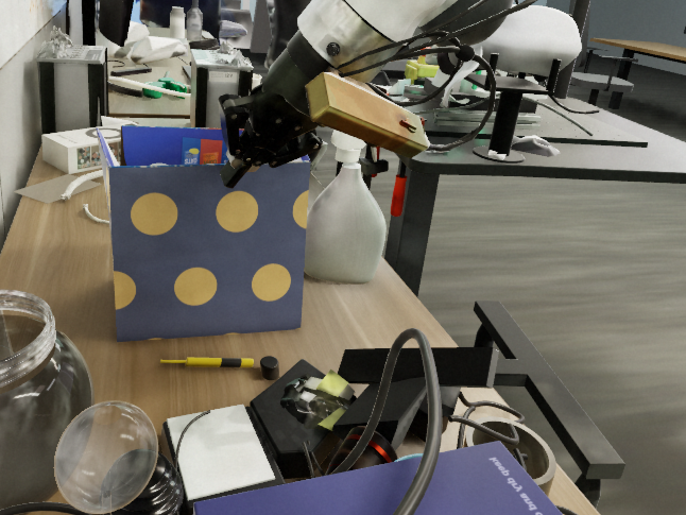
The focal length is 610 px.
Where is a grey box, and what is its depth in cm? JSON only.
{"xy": [67, 68], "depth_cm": 138.2}
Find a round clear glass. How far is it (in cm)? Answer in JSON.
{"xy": [90, 470], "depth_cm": 42.1}
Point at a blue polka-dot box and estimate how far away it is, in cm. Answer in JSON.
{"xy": [215, 258], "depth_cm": 75.0}
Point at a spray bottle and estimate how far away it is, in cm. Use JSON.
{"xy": [352, 245], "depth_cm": 91.4}
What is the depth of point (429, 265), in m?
2.37
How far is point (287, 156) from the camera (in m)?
0.63
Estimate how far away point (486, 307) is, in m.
1.72
